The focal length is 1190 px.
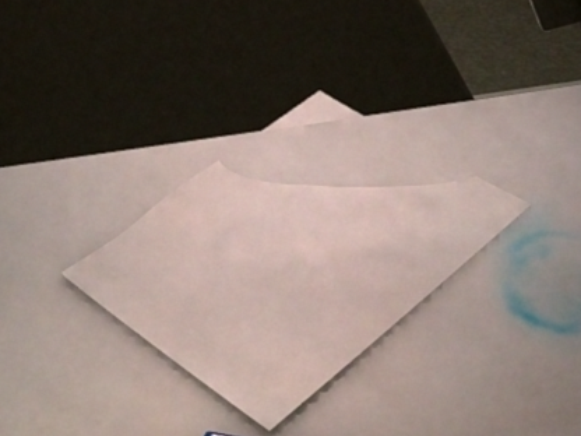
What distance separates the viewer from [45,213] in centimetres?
44.5

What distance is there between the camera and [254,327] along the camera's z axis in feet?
1.317

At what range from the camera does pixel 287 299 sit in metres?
0.412

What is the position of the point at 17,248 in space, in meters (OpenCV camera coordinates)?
(-0.100, 0.011, 0.432)

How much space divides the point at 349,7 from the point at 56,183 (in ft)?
1.494

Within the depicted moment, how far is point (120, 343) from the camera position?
399mm

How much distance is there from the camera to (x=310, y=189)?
1.494 ft

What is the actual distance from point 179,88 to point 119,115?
0.047m

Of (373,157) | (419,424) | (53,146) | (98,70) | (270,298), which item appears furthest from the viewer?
(98,70)

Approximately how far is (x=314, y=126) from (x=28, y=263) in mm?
130

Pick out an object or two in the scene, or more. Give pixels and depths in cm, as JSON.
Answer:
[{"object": "white paper sheet", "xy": [281, 255], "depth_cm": 42.8}]

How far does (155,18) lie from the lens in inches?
33.88

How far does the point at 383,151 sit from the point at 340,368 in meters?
0.114

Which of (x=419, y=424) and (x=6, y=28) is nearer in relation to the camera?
(x=419, y=424)

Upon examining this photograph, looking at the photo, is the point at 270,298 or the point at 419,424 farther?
the point at 270,298

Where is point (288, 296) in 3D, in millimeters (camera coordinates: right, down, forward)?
(-1, 27, 413)

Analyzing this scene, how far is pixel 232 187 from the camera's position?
456 millimetres

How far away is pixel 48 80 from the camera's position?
2.647ft
